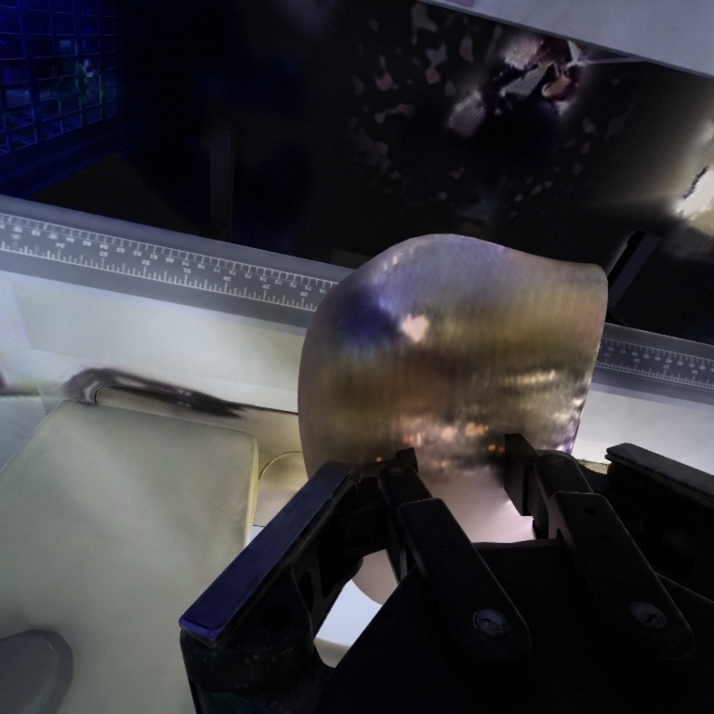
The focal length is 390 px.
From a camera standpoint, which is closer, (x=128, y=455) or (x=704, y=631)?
(x=704, y=631)

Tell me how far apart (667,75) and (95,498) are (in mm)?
1167

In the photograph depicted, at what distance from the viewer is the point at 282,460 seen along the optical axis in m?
0.358

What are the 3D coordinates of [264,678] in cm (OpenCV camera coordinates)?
(-1.6, 5.6, 6.8)

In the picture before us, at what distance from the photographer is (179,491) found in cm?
28.0

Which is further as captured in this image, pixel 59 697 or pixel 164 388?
pixel 164 388

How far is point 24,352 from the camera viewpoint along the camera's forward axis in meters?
0.288

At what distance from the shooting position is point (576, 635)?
2.66 inches

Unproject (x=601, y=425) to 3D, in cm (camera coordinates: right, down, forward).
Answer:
(20.6, 5.8, 33.3)

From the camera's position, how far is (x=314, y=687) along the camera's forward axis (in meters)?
0.068

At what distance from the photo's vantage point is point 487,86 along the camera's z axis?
2.641 feet

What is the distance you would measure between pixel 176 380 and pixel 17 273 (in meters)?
0.117

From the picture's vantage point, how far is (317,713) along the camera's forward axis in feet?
0.200

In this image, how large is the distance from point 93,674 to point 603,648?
239 millimetres

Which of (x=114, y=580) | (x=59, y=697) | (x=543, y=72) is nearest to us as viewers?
(x=59, y=697)

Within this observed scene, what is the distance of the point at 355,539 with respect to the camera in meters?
0.113

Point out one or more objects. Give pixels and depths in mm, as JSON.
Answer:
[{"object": "blue plastic basket", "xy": [91, 126], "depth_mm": 497}]

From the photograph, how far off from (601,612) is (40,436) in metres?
0.343
